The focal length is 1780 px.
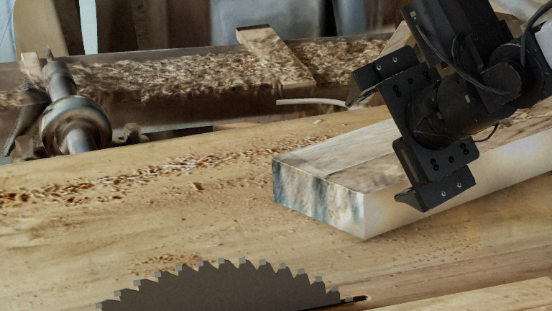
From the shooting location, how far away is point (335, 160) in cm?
182.0

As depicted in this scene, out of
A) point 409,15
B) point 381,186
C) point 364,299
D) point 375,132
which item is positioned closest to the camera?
point 409,15

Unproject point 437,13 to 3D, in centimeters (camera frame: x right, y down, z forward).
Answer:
(13.9, -12.2, 152.7)

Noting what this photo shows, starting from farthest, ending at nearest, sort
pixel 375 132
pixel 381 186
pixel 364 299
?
1. pixel 375 132
2. pixel 381 186
3. pixel 364 299

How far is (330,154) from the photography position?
1836 mm

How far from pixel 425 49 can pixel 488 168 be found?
323 millimetres

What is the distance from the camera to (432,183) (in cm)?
163.0

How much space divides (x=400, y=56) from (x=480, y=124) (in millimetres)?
141

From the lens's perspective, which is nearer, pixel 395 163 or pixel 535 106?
pixel 395 163

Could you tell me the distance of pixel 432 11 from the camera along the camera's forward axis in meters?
1.528

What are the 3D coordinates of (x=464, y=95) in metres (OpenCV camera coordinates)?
(0.162, -0.052, 1.524)

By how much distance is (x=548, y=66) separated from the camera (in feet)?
4.758

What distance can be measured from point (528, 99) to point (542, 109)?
0.452 metres

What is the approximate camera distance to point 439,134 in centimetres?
157.9

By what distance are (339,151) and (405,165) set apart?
8.91 inches

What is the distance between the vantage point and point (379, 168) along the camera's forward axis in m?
1.798

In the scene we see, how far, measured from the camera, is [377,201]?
175.6cm

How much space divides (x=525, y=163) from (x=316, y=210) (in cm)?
23.3

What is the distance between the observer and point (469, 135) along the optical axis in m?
1.577

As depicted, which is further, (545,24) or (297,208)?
(297,208)

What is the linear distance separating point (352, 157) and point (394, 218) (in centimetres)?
8.8

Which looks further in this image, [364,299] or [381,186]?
[381,186]

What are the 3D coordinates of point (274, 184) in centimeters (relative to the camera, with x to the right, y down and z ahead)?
(-0.1, 3.0, 184.3)
